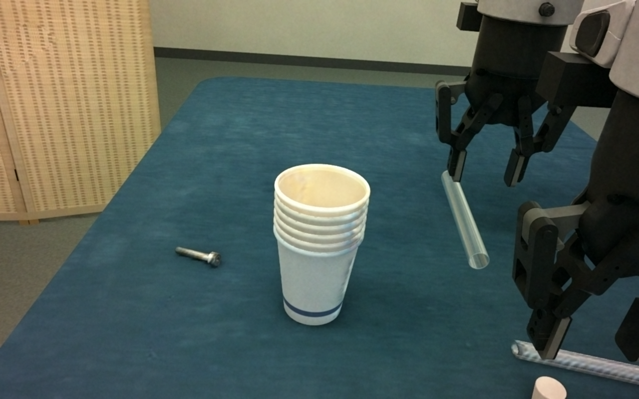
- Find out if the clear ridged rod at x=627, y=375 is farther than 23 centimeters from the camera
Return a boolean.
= true
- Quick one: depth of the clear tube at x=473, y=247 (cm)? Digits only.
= 50.9
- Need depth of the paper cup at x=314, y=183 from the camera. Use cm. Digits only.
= 41.9
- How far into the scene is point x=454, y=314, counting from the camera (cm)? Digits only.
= 44.7
